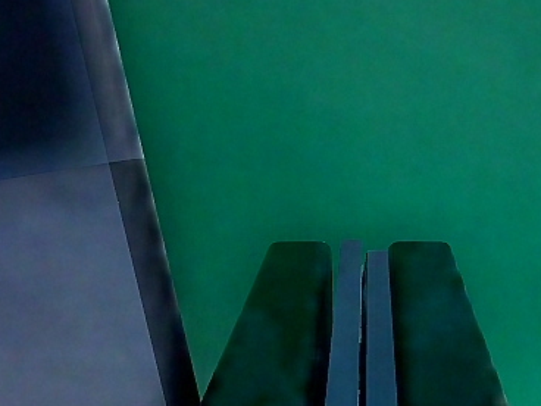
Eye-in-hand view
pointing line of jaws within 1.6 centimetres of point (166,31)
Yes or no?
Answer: no
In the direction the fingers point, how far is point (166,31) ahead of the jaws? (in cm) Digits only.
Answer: 3.2
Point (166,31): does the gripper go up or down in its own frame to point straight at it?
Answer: up
